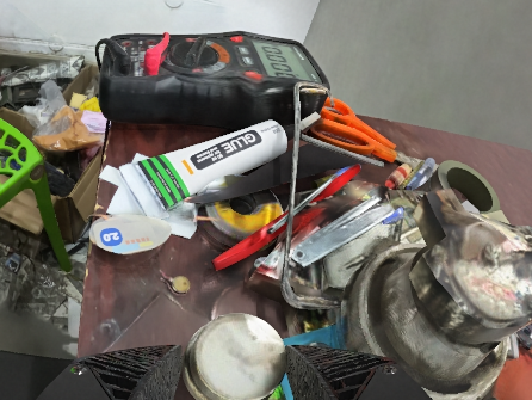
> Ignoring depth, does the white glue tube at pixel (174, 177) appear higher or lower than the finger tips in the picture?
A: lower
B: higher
B
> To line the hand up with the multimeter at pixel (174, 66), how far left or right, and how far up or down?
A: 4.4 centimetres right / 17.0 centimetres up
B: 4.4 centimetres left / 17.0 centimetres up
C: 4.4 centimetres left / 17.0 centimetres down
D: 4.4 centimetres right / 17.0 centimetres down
B
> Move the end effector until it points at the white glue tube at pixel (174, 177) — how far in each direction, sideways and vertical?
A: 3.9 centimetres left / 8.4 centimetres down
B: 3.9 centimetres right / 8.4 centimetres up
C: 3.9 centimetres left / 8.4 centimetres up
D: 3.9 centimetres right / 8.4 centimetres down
C
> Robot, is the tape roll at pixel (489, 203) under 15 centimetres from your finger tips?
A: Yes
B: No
B
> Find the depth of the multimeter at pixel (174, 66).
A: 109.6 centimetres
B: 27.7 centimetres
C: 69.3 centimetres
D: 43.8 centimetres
B
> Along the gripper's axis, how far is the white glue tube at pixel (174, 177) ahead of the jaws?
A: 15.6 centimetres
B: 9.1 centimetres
B
